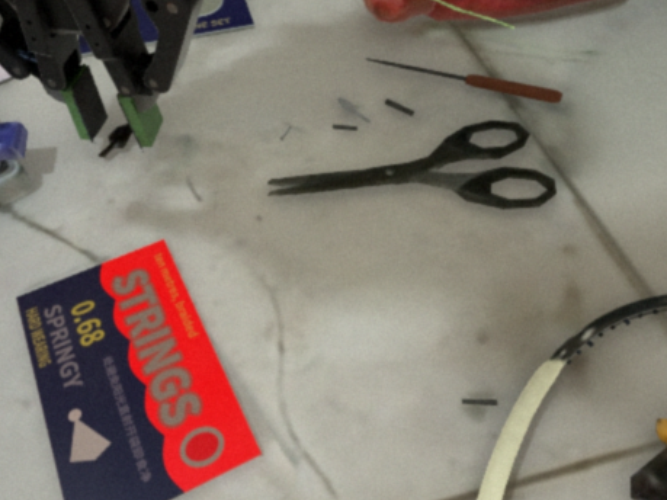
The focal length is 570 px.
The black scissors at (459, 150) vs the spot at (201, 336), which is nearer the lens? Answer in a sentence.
The nearer to the camera, of the black scissors at (459, 150) and the spot at (201, 336), is the spot at (201, 336).
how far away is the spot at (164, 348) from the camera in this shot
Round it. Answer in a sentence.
The estimated depth of the spot at (164, 348) from the camera is 27 centimetres.
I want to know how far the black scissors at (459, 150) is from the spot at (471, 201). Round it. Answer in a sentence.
The distance separating the black scissors at (459, 150) and the spot at (471, 201) is roughly 4 centimetres.
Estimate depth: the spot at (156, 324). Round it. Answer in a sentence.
The range from the camera to the spot at (156, 324) is 28 centimetres.
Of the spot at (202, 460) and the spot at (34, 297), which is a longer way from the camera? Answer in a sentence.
Checking the spot at (202, 460) against the spot at (34, 297), the farther from the camera turns out to be the spot at (34, 297).
